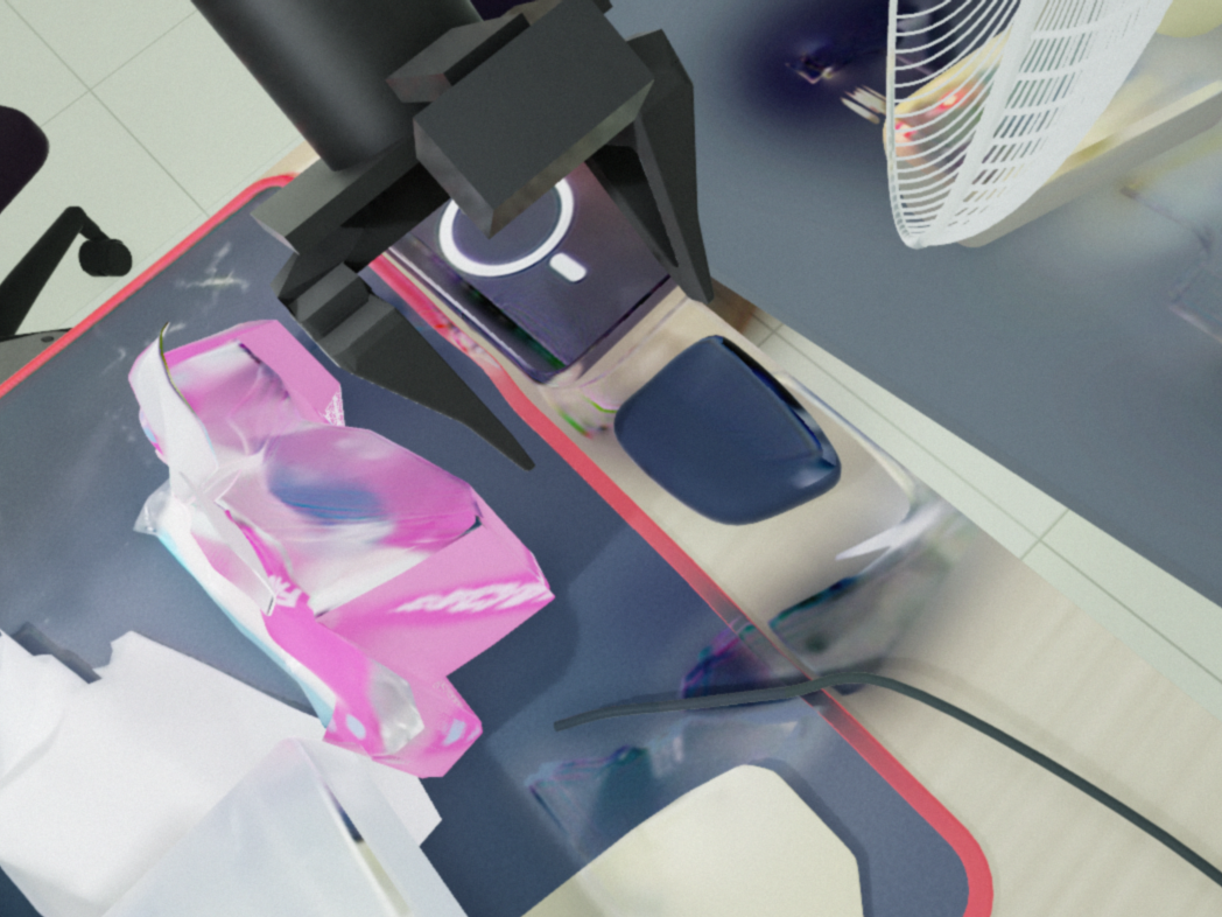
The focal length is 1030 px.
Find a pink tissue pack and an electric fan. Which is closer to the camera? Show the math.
Pink tissue pack: at (373, 520), depth ~ 29.8 cm
Electric fan: at (952, 154), depth ~ 54.8 cm
Compare the depths: 29.8 < 54.8
Answer: pink tissue pack
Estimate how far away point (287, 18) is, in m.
0.239
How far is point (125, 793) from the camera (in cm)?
33.4
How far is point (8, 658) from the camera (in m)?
0.365
